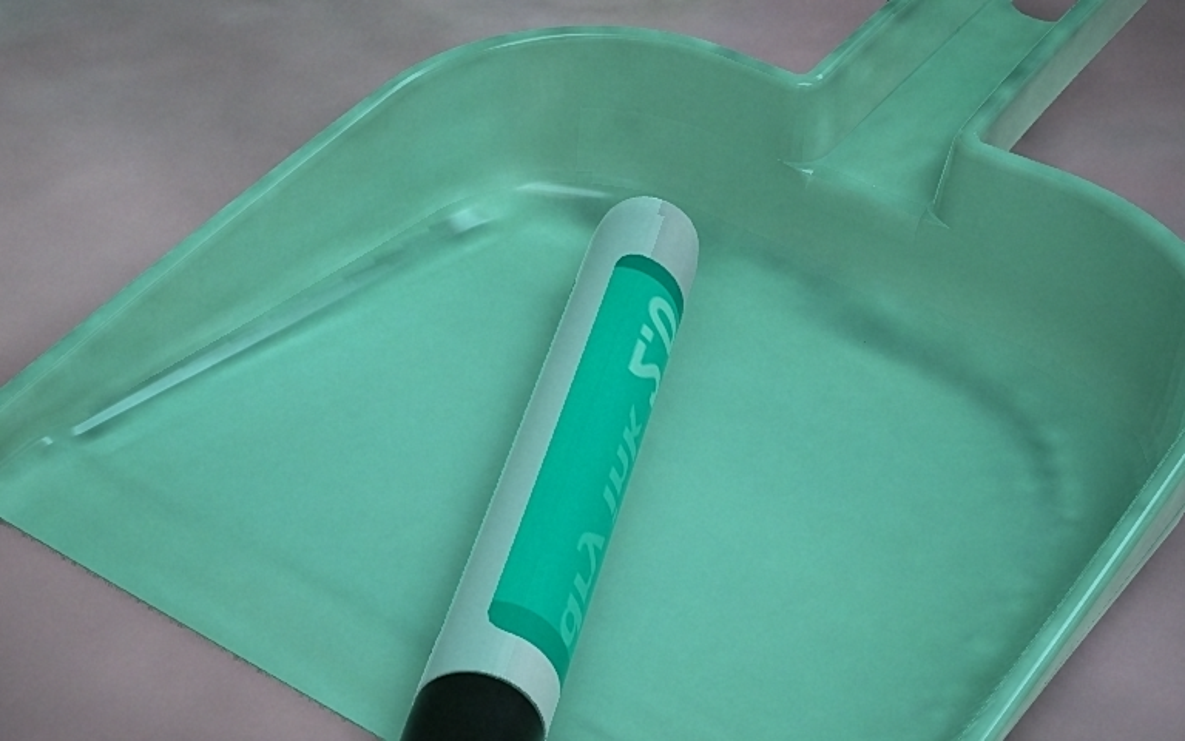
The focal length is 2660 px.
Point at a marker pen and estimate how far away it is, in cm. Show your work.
Position in the image: (625, 261)
Endpoints: (512, 441), (629, 480)
Span in pixels = sqrt((629 - 512)^2 + (480 - 441)^2) = 123 px
True span ≈ 1.6 cm
Distance from the camera = focal length * true span / span in pixels = 2660 * 1.6 / 123 = 34.6 cm
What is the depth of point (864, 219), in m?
0.402
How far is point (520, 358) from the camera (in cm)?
39.1
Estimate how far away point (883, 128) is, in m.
0.411
